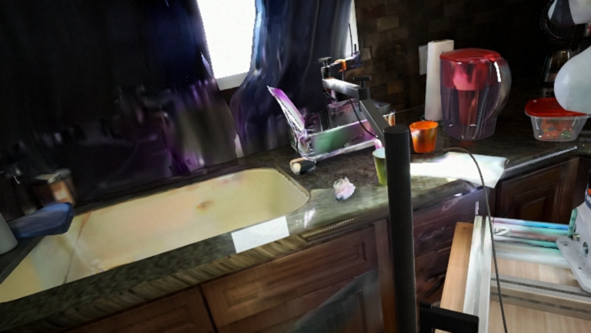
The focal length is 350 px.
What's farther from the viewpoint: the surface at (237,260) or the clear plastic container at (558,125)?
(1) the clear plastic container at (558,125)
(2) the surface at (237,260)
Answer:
1
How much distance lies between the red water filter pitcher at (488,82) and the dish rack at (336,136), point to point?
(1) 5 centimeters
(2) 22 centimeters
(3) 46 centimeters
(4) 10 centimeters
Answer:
3
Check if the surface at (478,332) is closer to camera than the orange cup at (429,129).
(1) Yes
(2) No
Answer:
1
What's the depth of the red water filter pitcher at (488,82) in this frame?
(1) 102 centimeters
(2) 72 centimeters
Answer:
1
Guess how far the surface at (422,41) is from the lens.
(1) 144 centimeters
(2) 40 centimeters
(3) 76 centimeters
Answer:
1
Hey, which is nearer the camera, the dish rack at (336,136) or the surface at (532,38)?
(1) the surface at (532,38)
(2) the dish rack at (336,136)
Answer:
2
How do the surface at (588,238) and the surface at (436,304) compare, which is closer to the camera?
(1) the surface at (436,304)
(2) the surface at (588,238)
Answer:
2
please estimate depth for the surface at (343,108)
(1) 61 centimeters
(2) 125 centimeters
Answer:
2
